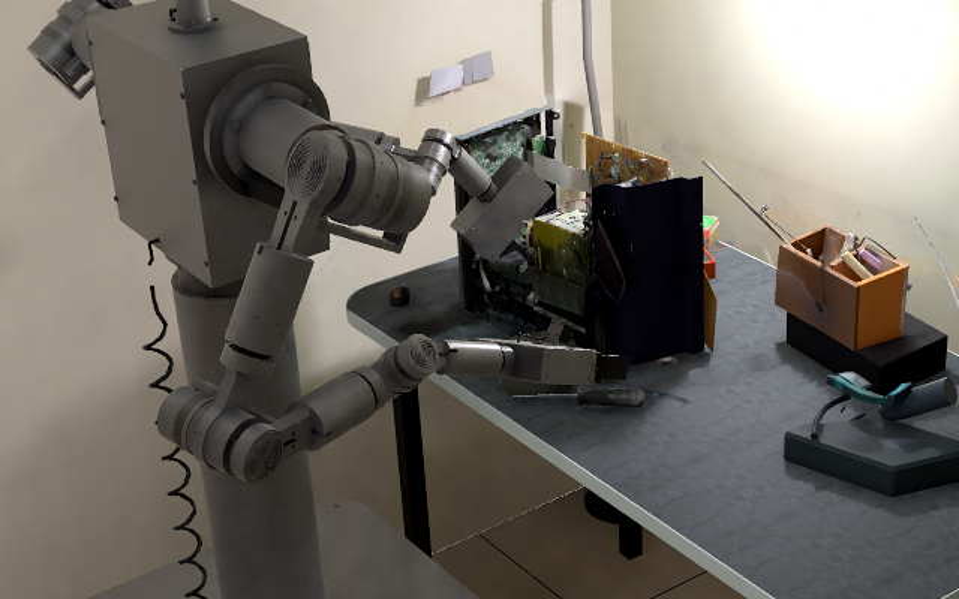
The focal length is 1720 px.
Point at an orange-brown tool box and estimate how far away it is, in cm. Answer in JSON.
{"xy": [859, 318], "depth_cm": 250.8}
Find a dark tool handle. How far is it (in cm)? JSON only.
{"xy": [622, 400], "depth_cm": 251.9}
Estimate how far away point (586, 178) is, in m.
2.756
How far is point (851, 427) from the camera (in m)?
2.364
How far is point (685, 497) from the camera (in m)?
2.314
